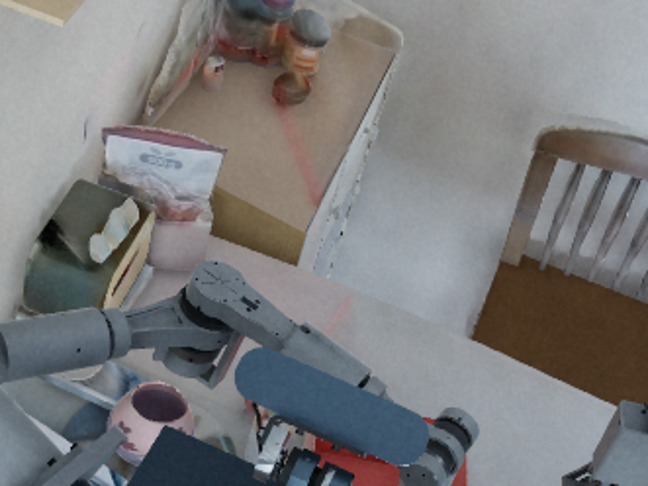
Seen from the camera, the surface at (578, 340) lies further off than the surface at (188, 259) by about 0.51 metres.
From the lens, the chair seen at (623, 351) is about 2.65 metres away.
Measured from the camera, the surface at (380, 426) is 1.06 metres away.
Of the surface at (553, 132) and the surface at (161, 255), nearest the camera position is the surface at (161, 255).
